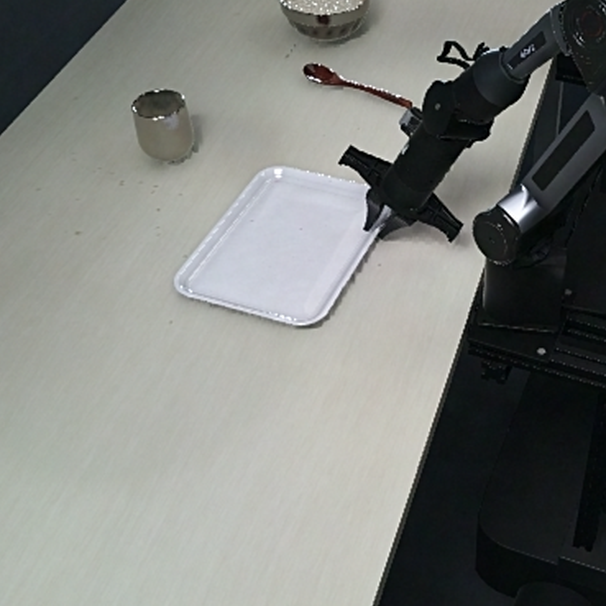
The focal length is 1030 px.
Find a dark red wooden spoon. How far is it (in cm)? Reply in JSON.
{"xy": [312, 69], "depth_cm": 153.1}
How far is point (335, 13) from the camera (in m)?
1.53
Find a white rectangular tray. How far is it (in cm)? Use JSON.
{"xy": [298, 258], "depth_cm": 124.8}
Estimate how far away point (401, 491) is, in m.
1.02
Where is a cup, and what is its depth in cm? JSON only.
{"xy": [171, 120], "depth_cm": 133.2}
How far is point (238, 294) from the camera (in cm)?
120.6
